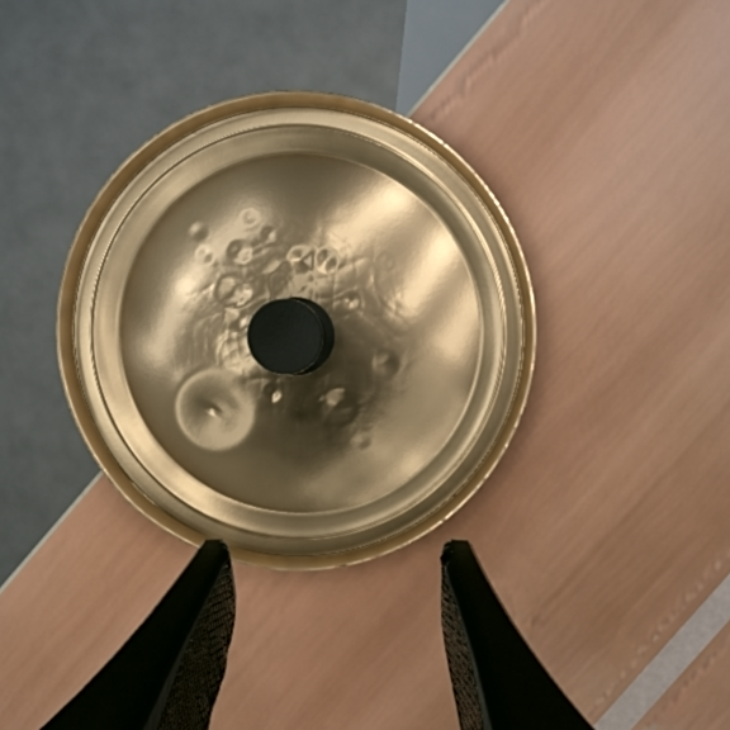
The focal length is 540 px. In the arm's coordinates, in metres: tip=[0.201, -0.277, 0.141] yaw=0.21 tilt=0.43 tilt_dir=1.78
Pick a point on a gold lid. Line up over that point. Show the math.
Gold lid: at (246, 325)
Going straight down, the gripper lands at: (350, 486)
Offset right in the image: about -0.035 m
Offset up in the image: about 0.060 m
Image right, in the arm's axes = (cos(yaw), sin(yaw)) = (cos(0.21), sin(0.21)) = (0.978, 0.208)
Image up, in the arm's axes = (-sin(yaw), cos(yaw)) = (-0.208, 0.978)
Move = offset right * image right + offset up * image up = -0.035 * (0.978, 0.208) + 0.060 * (-0.208, 0.978) = (-0.047, 0.051) m
New position = tip + move = (0.201, -0.277) + (-0.047, 0.051) = (0.154, -0.226) m
Distance to move = sqrt((-0.047)^2 + 0.051^2) = 0.069 m
Lined up before moving (within 0.02 m)? 0.069 >= 0.02, so no
